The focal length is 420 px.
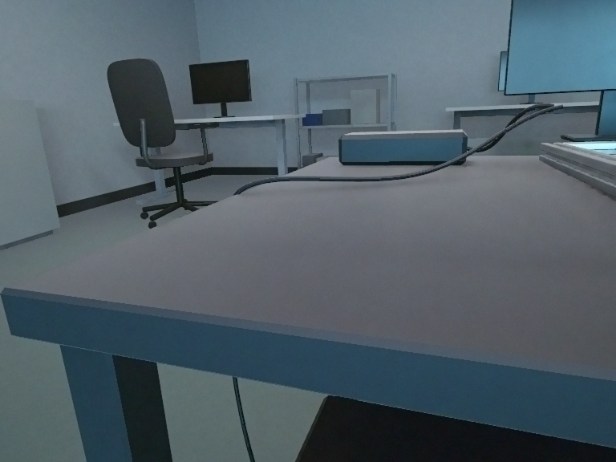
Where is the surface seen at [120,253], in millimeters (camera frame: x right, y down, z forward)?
(-91, 11, 202)

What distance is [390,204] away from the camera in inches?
10.95

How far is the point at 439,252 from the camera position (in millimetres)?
183

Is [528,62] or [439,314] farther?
[528,62]

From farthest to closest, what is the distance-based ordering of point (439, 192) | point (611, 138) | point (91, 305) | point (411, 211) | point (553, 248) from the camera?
point (611, 138) → point (439, 192) → point (411, 211) → point (553, 248) → point (91, 305)

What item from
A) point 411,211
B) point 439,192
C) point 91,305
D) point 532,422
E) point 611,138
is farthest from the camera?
point 611,138

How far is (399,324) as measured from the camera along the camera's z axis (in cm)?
12.4

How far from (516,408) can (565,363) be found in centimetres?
1.7

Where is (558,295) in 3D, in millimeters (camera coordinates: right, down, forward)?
(83, 21, 138)

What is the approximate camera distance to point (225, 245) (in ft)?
0.679

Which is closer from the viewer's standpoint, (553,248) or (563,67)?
(553,248)

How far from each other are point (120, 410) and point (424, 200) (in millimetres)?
218

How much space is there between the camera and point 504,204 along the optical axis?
0.266 m

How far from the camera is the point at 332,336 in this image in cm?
12.1

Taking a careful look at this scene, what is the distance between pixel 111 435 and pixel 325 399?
0.823 feet

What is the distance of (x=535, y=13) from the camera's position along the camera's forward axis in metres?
1.120

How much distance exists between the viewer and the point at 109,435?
18.4cm

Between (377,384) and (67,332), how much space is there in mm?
117

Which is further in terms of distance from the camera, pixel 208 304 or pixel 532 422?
pixel 208 304

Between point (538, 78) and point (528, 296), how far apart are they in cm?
125.0

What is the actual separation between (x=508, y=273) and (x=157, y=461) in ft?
0.602

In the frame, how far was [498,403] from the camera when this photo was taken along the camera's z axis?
109 millimetres

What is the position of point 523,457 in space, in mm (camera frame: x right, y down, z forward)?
(166, 175, 321)
